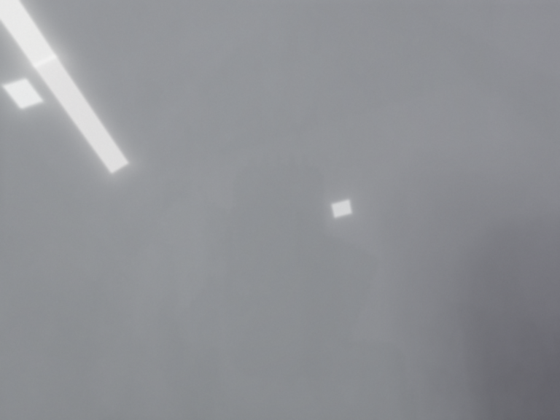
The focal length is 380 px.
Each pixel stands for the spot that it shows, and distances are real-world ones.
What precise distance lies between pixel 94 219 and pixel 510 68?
0.089 m

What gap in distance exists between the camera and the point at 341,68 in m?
0.076

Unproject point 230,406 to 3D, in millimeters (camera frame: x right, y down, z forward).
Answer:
(-10, 39, 76)

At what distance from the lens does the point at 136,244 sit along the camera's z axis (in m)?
0.076

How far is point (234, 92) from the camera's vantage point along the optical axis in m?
0.076

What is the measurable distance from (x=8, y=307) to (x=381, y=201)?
0.253 feet

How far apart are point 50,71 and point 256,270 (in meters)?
0.057

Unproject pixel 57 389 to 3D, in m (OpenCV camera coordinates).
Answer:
(-0.044, 0.036, 0.076)

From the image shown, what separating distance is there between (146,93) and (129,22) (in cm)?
1.4

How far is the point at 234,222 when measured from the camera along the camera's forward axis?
2.99 inches

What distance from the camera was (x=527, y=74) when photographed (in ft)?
0.252

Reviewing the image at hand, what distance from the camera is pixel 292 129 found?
3.00 inches

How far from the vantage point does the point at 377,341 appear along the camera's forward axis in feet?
0.250

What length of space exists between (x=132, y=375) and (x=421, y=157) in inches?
2.84

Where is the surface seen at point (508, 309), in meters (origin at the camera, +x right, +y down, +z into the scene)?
(0.046, 0.020, 0.076)

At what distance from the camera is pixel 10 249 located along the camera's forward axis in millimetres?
75

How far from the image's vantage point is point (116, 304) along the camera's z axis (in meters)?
0.076
